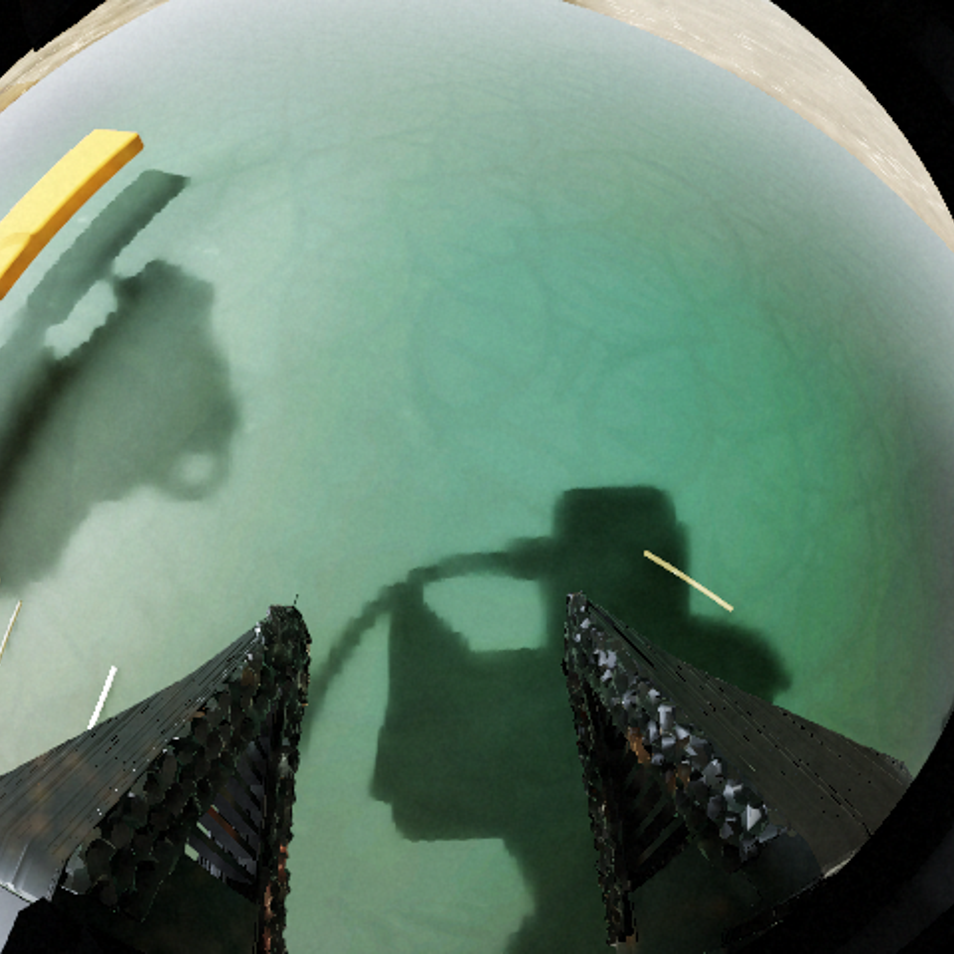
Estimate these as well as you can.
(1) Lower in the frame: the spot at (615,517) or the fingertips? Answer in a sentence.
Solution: In the frame, the fingertips appear lower than the spot at (615,517).
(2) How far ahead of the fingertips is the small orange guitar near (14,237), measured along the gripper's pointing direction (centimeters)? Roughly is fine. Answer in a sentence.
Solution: Measured along the approach axis, the fingertips are short of the small orange guitar near (14,237) by 12 centimeters.
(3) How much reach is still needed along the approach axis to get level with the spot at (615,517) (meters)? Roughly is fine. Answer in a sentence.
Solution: For the fingertips to be even with the spot at (615,517), the arm must advance 0.07 meters.
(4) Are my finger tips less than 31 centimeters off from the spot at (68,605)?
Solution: Yes.
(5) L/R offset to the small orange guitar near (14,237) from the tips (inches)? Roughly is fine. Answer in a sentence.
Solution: The left-right offset of the small orange guitar near (14,237) with respect to the end effector is 8 inches to the left.
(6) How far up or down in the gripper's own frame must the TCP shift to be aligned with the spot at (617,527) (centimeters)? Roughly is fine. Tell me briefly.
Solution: Move 2 centimeters down.
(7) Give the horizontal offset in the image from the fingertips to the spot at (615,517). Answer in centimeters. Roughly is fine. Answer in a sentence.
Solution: Measured sideways from the fingers, the position of the spot at (615,517) is 7 centimeters to the right.
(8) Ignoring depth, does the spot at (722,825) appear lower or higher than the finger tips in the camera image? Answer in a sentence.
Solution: In the camera image, the spot at (722,825) appears lower than the finger tips.
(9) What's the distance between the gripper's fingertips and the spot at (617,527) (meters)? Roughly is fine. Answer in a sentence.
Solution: The distance from the fingertips to the spot at (617,527) is 0.10 meters.
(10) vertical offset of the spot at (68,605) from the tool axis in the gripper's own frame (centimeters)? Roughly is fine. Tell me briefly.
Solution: Go 4 centimeters down.
